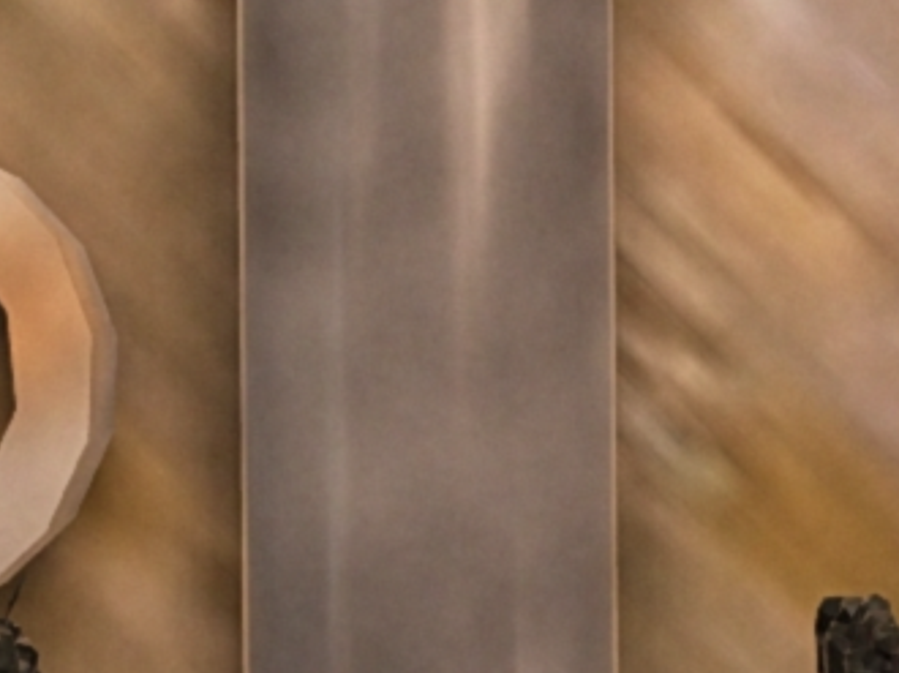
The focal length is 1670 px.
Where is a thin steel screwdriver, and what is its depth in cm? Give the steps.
Pixel: (369, 508)
Edge pixels: (242, 460), (615, 457)
Apparent size = √((615 − 242)² + (460 − 457)²) = 373 px
Real size ≈ 2.3 cm
Distance from the camera = focal length × real size ÷ apparent size = 1670 × 2.3 ÷ 373 = 10.3 cm
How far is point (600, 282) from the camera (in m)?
0.101
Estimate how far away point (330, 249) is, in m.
0.097
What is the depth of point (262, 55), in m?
0.101
